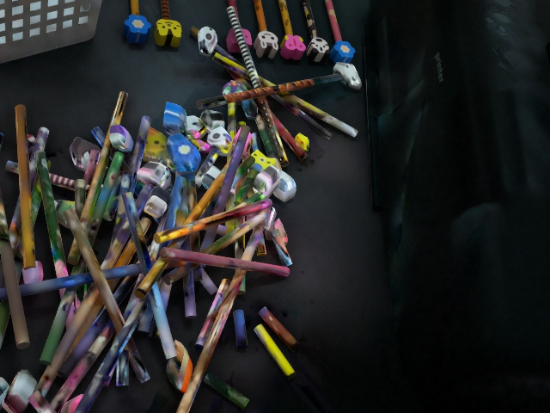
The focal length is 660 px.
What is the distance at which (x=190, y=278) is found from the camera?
0.469 metres

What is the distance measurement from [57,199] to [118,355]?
5.62 inches

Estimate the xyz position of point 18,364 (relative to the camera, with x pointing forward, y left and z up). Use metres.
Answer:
(0.415, 0.162, -0.100)

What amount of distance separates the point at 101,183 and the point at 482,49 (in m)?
0.328

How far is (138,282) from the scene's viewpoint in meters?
0.457

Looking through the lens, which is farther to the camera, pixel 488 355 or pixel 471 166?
pixel 471 166

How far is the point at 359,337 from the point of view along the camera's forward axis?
506 millimetres

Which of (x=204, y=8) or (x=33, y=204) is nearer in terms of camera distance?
(x=33, y=204)

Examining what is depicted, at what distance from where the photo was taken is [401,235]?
0.543 metres

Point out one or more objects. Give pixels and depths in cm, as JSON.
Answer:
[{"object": "blue flower pencil", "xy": [188, 152], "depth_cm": 49.6}]

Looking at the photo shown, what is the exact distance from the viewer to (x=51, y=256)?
1.531 ft

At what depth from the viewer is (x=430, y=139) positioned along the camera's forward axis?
53.3 cm

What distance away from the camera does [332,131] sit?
621 mm

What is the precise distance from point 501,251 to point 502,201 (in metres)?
0.041

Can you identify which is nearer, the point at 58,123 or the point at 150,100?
the point at 58,123

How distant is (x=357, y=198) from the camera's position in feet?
1.938

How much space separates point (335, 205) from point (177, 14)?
0.781 feet

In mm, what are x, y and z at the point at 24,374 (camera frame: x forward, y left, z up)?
(399, 152, -102)
